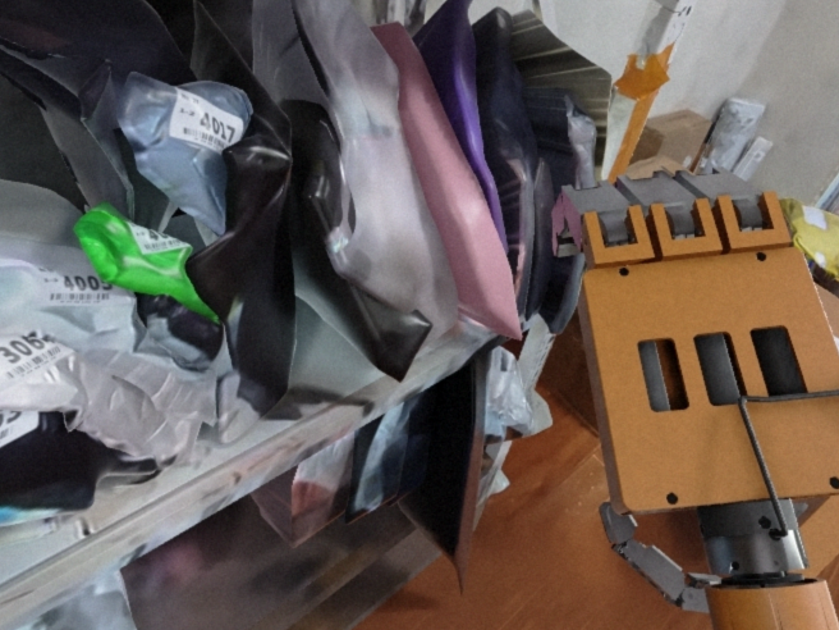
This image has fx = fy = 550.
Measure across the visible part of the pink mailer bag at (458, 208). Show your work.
Real span ≈ 43.8 cm
Opposite edges: (401, 23), (498, 334)
Apparent span = √((498 − 401)² + (334 − 23)²) = 326 px
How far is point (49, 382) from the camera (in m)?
0.415
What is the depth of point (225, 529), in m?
1.082
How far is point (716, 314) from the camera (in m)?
0.278
